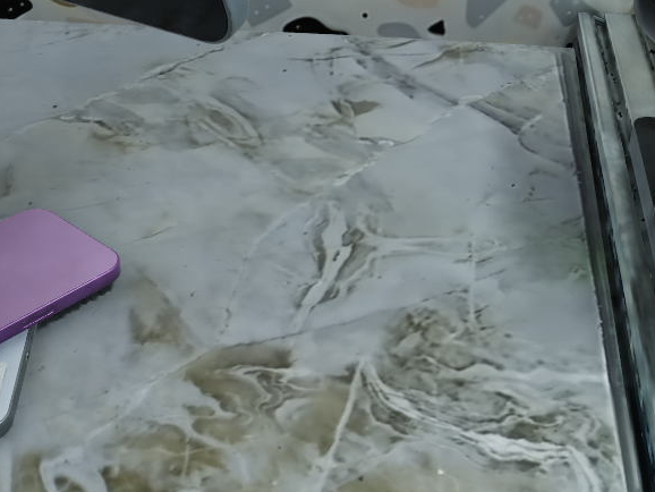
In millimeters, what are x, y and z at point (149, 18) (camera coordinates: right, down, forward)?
(-43, -55, 244)

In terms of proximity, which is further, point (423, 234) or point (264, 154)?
point (264, 154)

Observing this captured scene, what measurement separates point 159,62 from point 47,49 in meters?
0.082

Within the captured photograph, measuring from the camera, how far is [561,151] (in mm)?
575

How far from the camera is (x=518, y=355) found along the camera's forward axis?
43.2cm

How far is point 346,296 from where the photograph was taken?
46.3cm

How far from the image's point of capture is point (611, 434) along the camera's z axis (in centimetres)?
39.6

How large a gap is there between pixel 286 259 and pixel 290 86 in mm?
185

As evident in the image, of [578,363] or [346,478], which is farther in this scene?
[578,363]

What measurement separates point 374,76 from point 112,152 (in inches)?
7.06

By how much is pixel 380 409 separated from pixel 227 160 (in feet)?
0.683

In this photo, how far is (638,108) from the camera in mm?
622

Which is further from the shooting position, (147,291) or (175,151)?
(175,151)

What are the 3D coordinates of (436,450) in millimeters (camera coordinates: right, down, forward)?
(41, 77, 386)

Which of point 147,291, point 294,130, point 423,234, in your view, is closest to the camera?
point 147,291

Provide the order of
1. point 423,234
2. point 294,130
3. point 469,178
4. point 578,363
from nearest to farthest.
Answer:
1. point 578,363
2. point 423,234
3. point 469,178
4. point 294,130

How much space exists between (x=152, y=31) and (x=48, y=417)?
38.2cm

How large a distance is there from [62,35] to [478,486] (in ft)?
1.546

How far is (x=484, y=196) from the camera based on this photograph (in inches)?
21.02

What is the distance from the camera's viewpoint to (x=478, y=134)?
589 millimetres

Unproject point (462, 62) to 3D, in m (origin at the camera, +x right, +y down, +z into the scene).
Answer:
(0.088, -0.119, 0.667)

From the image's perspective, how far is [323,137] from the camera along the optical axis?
1.915 ft

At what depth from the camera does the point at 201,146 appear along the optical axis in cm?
57.5
